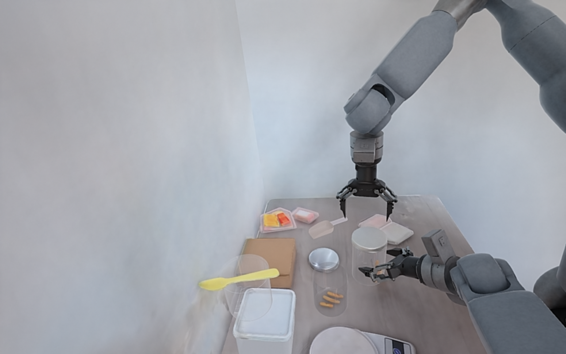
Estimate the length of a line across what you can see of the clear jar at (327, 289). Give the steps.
True span ≈ 8.6 cm
Opposite edges: (313, 289), (348, 289)
Span in the image = 348 - 313 = 35 px
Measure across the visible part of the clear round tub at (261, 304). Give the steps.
True span ≈ 9.8 cm
Opposite edges: (228, 306), (271, 296)
Span in the image = √((271 - 228)² + (306 - 296)²) = 44 px
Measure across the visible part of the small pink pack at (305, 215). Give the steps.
True span ≈ 9.3 cm
Opposite edges: (293, 211), (315, 219)
Span in the image = √((315 - 293)² + (219 - 211)²) = 23 px
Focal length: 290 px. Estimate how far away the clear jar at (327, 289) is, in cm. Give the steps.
Distance from the camera = focal length × true span / span in the image = 290 × 8.6 / 35 = 71.3 cm
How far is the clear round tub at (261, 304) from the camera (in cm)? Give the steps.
Distance from the camera = focal length × true span / span in the image = 290 × 9.8 / 44 = 64.6 cm
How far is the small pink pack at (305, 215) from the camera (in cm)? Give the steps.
Distance from the camera = focal length × true span / span in the image = 290 × 9.3 / 23 = 117.3 cm
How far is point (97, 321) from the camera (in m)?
0.343
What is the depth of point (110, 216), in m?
0.371
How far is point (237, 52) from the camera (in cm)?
94.3
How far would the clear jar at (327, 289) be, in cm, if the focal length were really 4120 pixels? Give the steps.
Distance from the camera = focal length × true span / span in the image = 4120 × 8.6 / 35 = 1012.3 cm
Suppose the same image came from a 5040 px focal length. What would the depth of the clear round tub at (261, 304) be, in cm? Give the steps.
Distance from the camera = focal length × true span / span in the image = 5040 × 9.8 / 44 = 1122.5 cm
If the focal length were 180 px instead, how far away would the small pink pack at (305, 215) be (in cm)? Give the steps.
Distance from the camera = focal length × true span / span in the image = 180 × 9.3 / 23 = 72.8 cm
